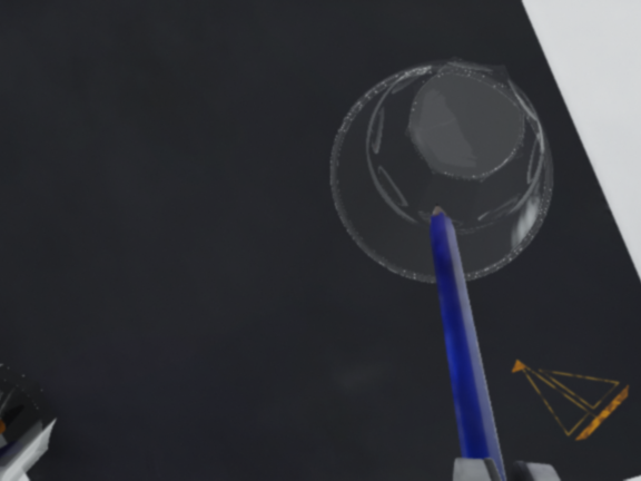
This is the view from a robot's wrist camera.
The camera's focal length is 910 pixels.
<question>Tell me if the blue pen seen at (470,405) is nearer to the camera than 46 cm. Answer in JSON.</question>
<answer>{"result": true}</answer>
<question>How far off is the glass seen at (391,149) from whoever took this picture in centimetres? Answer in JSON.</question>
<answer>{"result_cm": 39.1}</answer>
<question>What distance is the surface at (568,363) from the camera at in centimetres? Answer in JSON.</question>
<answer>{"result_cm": 45.1}</answer>
